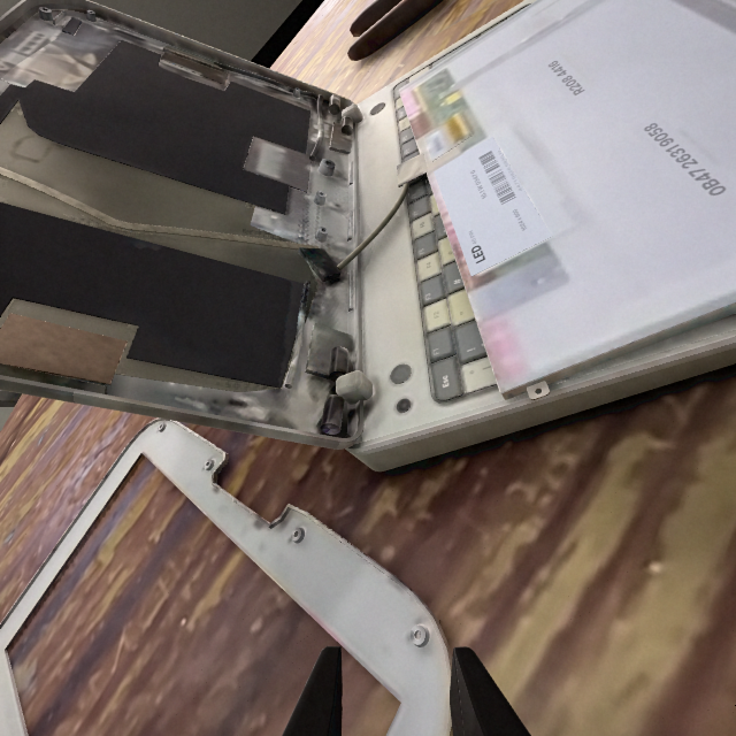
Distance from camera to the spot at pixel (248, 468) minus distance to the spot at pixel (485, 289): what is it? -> 6.5cm
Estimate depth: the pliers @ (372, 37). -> 41.8cm
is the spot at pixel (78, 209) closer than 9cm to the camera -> nope
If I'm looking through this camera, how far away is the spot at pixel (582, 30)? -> 23.1cm
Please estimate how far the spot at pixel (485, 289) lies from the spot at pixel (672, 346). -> 6.2cm
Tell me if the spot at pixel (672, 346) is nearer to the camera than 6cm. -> nope
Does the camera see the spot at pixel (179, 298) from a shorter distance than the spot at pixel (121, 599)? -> yep
